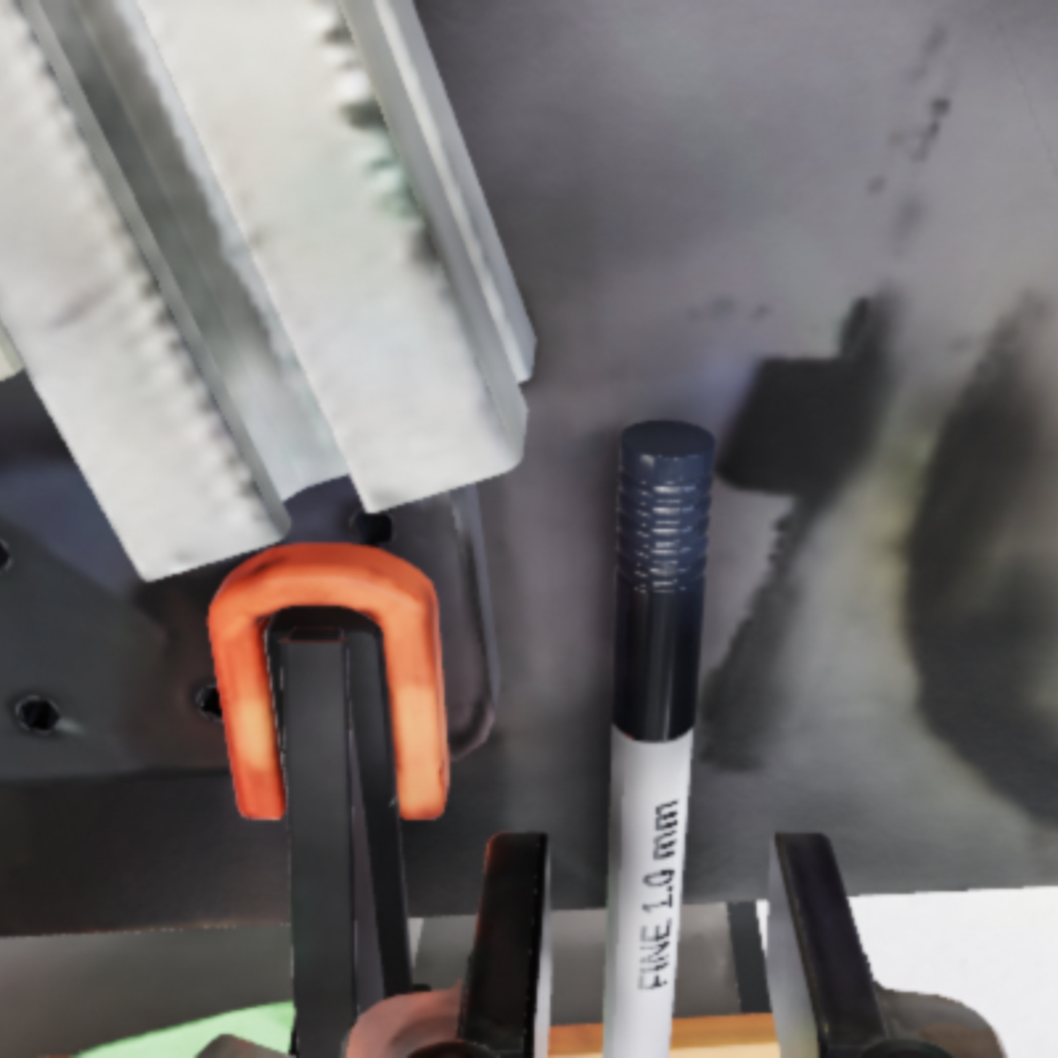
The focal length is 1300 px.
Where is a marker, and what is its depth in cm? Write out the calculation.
Pixel: (638, 842)
Edges: (608, 891), (679, 893)
Span in pixels = √((679 - 608)² + (893 - 891)²) = 71 px
True span ≈ 1.1 cm
Depth = focal length · true span / span in pixels = 1300 · 1.1 / 71 = 20.1 cm
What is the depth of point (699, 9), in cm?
15.3
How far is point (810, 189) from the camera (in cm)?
16.2
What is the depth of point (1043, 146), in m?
0.160
